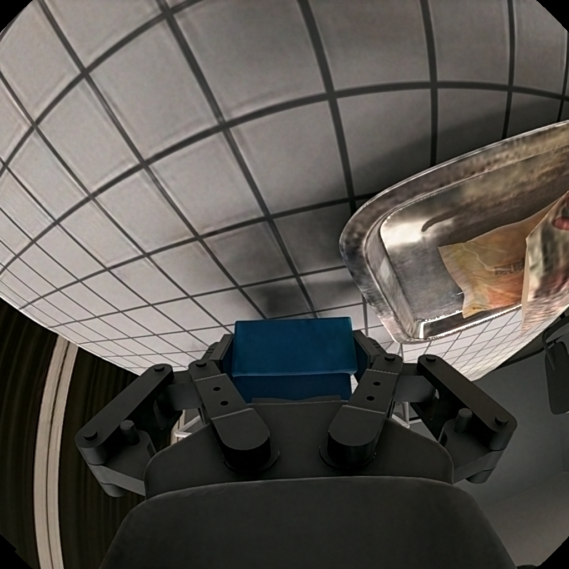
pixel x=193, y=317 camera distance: 0.197 meters.
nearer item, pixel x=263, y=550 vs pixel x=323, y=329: Pixel x=263, y=550.
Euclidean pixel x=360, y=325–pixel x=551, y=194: 0.178 meters.
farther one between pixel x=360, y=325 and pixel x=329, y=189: Pixel x=360, y=325.
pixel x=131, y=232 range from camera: 0.120 meters.
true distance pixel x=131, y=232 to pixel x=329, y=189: 0.101 meters.
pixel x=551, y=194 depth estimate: 0.086 meters.
